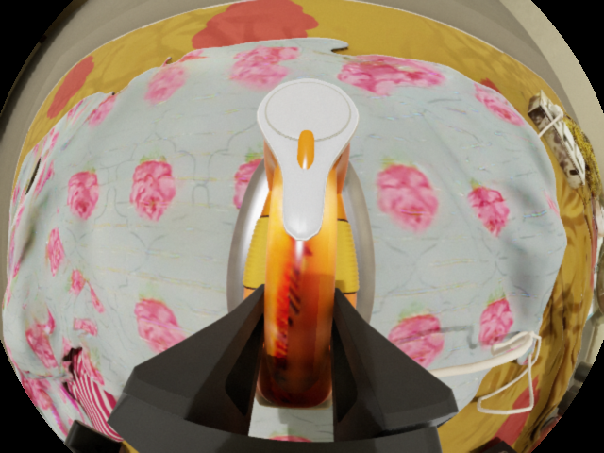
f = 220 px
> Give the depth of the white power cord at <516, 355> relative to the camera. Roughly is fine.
7 cm
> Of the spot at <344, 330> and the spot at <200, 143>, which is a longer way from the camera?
the spot at <200, 143>
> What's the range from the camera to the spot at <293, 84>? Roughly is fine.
10 cm
